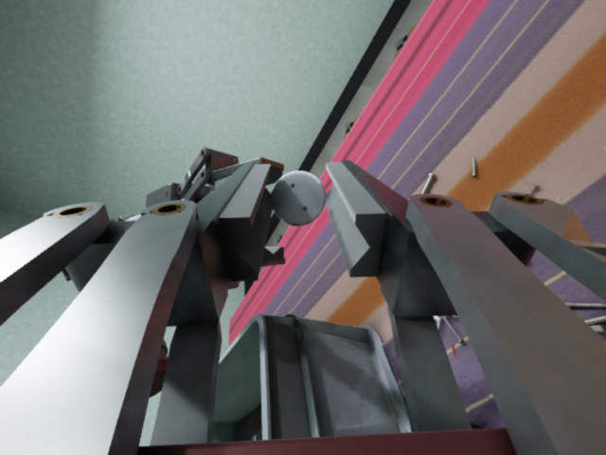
Prompt: In terms of distance to the camera, which is greater: the round grey cap at 306,204 or pixel 500,200? Reply in plain English.
Response: Farther: the round grey cap at 306,204

Prompt: Depth comparison between pixel 598,139 and pixel 355,304: which is farther? Reply in plain English.
Response: That's pixel 355,304.

Prompt: Between pixel 204,152 and pixel 371,168, what's closest to the camera? Reply in plain English.
Response: That's pixel 204,152.

Prompt: Estimate how far pixel 355,304 lies from the round grey cap at 306,204 in the physical scene. No need to be exact. Reply in plain English.
Response: approx 30cm

Prompt: the depth at pixel 281,384? No need to be exact. Reply in plain English.
Response: It's about 21cm away.

Prompt: Checking: how far is pixel 420,227 from my camera right now? No need to be exact. Reply in plain English.
Response: Roughly 4cm.

